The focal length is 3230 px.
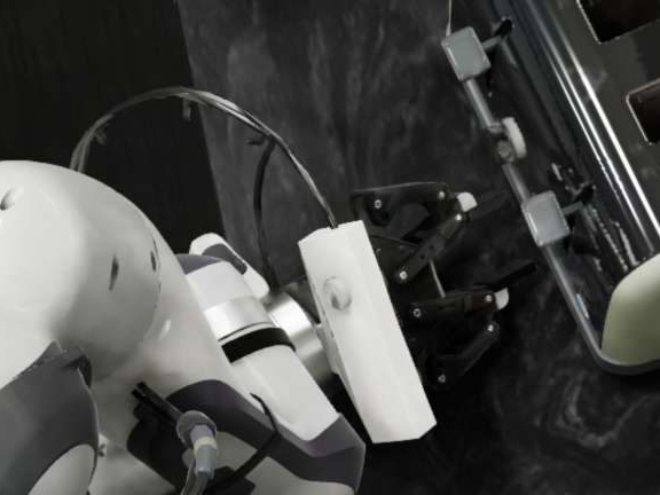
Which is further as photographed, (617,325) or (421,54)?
(421,54)

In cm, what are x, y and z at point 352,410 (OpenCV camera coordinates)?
(1.5, 10.6, 210.2)

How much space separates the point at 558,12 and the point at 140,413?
479 millimetres

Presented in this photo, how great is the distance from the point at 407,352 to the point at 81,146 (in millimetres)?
230

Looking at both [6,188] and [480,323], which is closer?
[6,188]

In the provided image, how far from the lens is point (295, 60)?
2.19m

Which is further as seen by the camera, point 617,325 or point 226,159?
point 226,159

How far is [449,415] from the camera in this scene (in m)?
2.10

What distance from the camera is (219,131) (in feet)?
7.13

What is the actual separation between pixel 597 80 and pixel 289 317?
0.24 m

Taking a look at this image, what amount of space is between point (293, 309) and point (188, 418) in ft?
1.30

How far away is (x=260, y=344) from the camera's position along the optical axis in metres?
1.84

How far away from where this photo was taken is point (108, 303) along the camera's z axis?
1568 millimetres

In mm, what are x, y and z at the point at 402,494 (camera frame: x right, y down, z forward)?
(47, 159, 2081)

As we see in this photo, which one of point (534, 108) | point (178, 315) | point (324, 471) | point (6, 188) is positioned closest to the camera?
point (6, 188)

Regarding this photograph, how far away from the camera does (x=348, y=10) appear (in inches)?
86.54

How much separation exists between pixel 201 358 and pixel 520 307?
0.49 meters

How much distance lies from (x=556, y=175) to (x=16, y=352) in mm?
595

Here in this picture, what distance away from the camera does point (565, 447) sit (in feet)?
6.84

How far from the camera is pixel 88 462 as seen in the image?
1491 millimetres

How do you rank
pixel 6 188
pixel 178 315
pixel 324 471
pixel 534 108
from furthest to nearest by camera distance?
pixel 534 108 → pixel 324 471 → pixel 178 315 → pixel 6 188

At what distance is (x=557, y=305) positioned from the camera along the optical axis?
211.7cm

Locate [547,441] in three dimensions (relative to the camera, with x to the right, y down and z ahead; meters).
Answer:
(0.140, 0.125, 2.087)
